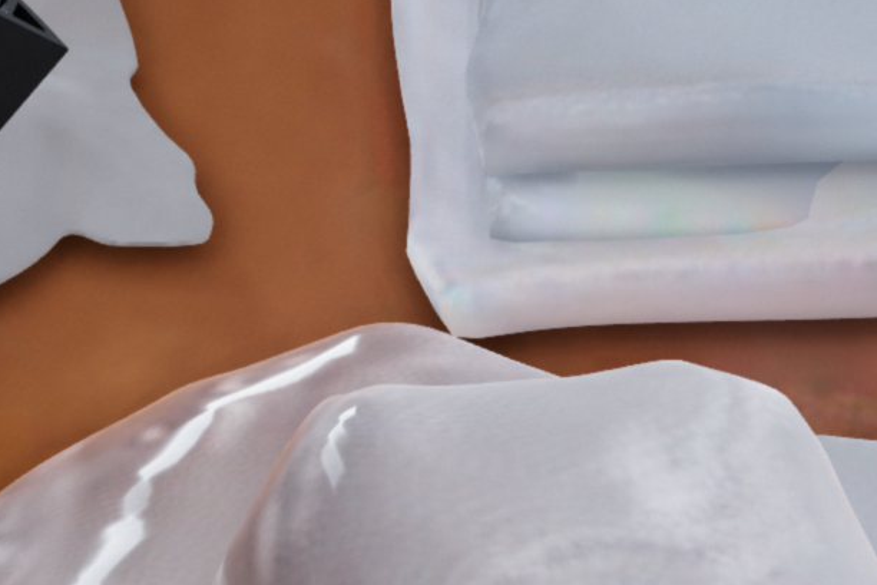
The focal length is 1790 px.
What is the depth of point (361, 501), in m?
0.240
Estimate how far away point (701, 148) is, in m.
0.400
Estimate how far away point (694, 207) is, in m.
0.398
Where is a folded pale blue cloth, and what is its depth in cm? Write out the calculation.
Position in the image: (715, 210)
Edges: (486, 203), (812, 199)
Apparent size = sqrt((812 - 486)^2 + (203 - 199)^2) = 326 px
True size ≈ 7.3 cm
Depth = focal length * true size / apparent size = 1790 * 7.3 / 326 = 40.1 cm
